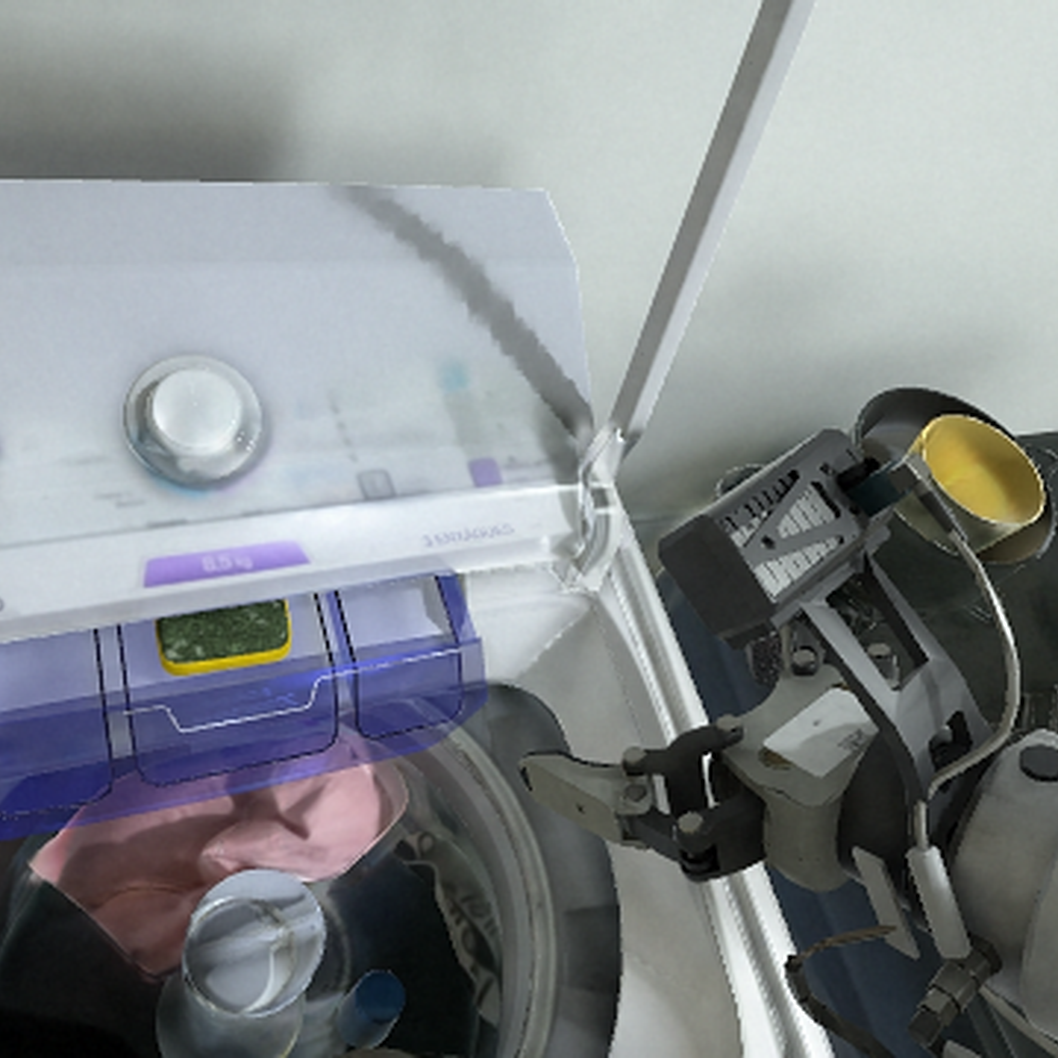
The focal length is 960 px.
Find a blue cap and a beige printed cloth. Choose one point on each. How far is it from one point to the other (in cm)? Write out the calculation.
Blue cap: at (377, 991), depth ≈ 74.7 cm
Beige printed cloth: at (436, 868), depth ≈ 76.8 cm
Gap in the image plane ≈ 9.9 cm
Depth gap = 76.8 − 74.7 = 2.1 cm
Total distance = √(gap in the image plane² + depth gap²) = √(9.9² + 2.1²) = 10.1 cm
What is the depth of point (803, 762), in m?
0.308
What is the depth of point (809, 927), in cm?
83.0
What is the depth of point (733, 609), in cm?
25.4
